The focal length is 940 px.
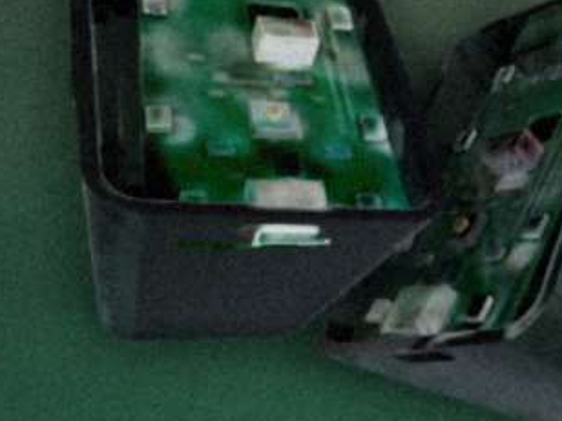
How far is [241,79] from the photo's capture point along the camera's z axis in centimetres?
12.1

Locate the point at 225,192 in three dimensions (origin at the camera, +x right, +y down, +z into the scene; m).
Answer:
(-0.006, -0.002, 0.110)

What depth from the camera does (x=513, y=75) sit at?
0.15 meters

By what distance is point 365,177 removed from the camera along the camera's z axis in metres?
0.12

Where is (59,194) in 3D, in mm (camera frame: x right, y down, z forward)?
(-30, -2, 138)

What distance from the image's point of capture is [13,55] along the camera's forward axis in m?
0.14

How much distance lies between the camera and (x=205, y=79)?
0.392 ft

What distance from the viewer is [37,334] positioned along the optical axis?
132 millimetres

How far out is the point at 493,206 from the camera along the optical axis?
0.13 meters

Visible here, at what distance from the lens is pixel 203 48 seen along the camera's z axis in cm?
12.3

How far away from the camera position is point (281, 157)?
113 millimetres

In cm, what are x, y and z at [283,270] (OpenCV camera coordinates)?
(0.1, 0.7, 11.5)
